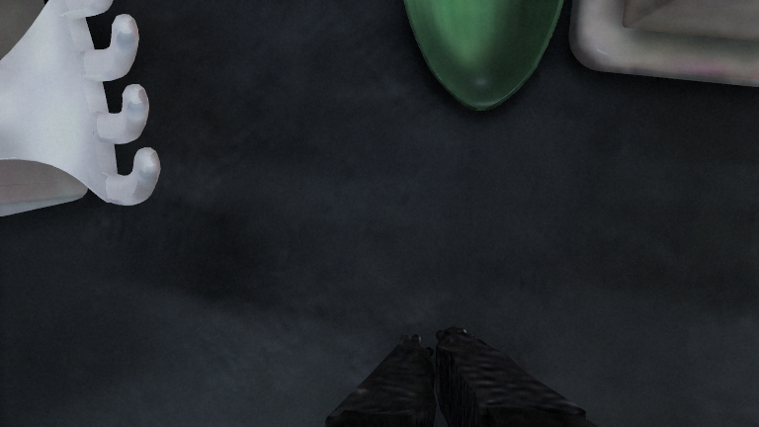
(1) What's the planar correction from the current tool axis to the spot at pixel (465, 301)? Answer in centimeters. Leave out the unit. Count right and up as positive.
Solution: 1.0, -1.4
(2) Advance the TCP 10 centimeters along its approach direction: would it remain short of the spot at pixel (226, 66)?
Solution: no
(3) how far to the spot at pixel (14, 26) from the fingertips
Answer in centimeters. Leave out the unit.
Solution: 9.6
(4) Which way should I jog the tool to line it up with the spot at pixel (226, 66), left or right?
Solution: left
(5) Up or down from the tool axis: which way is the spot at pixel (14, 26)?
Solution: up
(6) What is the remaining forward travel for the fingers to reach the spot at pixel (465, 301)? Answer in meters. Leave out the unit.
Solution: 0.029
